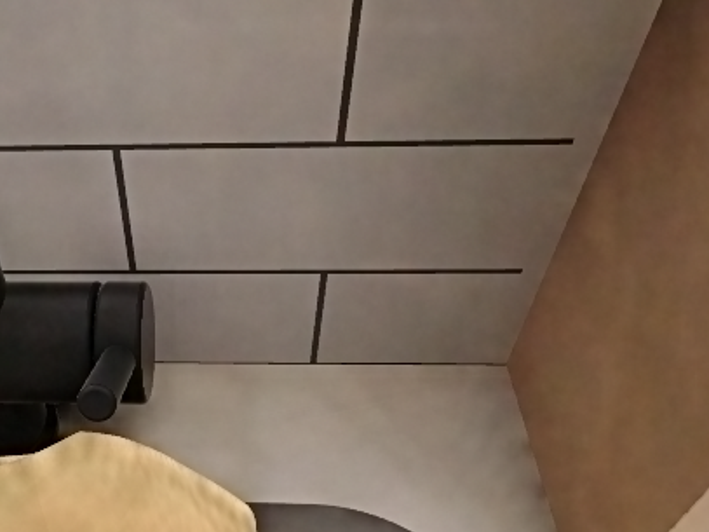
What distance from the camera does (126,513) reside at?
0.149m

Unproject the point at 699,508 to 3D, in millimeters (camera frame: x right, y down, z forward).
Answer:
(57, 42, 137)

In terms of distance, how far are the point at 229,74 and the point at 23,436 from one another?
0.101 meters

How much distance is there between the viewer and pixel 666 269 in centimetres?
15.0

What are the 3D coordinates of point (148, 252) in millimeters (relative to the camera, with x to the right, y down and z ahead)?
(-53, -3, 181)

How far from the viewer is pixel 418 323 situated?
210 millimetres

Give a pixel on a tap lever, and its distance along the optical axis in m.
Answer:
(112, 334), 0.150 m

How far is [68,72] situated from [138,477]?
86mm

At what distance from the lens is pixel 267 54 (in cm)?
15.3

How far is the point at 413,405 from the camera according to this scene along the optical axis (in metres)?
0.209

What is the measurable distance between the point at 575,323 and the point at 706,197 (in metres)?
0.050

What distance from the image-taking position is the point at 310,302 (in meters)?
0.200

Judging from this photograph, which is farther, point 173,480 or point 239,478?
point 239,478

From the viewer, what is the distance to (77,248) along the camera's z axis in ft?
0.582

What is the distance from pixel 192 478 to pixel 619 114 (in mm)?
117

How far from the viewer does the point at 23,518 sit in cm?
14.1
